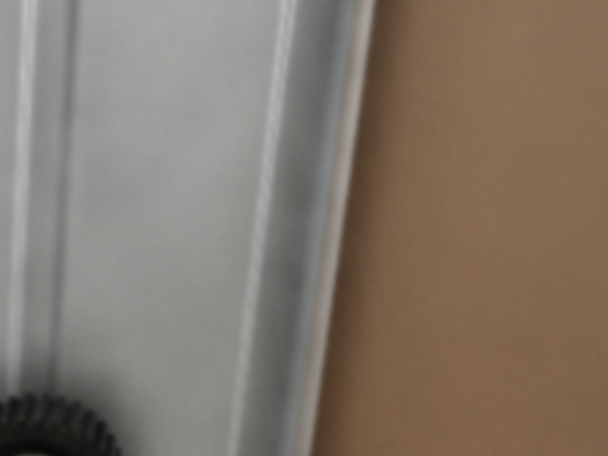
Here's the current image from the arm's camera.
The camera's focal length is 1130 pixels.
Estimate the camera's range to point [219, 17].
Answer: approximately 19 centimeters
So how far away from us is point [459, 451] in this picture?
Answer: approximately 23 centimeters
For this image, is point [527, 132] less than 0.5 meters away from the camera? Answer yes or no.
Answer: yes
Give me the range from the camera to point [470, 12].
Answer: approximately 20 centimeters
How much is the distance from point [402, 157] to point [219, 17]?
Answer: approximately 4 centimeters
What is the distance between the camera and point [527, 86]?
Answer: approximately 20 centimeters
